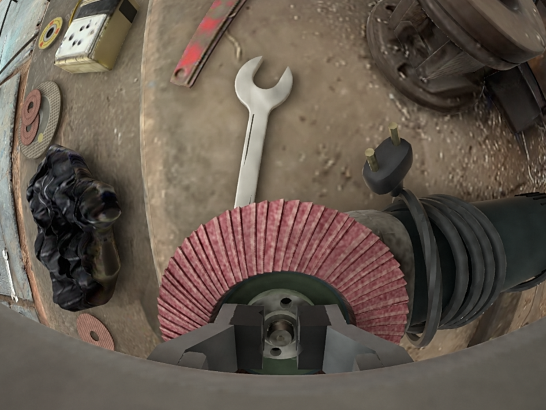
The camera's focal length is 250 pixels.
range to pixel (137, 119):
20.9 cm
the silver open end spanner at (253, 155) depth:
15.8 cm
depth at the socket box at (84, 52):
16.3 cm
direct distance pixel (470, 60)–the silver open end spanner at (253, 155):
16.1 cm
camera proximity the dark green angle grinder at (486, 255) vs the dark striped rag at (59, 207):
the dark green angle grinder
pixel (86, 386) vs pixel (545, 144) closest:
pixel (86, 386)
pixel (249, 339) vs pixel (470, 60) nearer camera:
pixel (249, 339)
direct distance pixel (137, 119)–the dark striped rag at (59, 207):
11.0 cm
